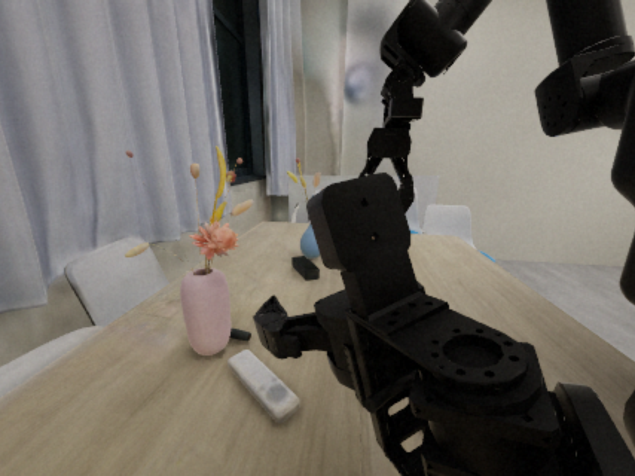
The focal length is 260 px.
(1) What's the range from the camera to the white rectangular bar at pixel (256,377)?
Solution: 392 mm.
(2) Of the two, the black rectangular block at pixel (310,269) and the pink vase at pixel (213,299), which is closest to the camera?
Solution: The pink vase.
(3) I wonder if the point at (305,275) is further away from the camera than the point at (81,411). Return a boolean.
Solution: True
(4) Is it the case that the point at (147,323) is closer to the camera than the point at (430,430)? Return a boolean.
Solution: False
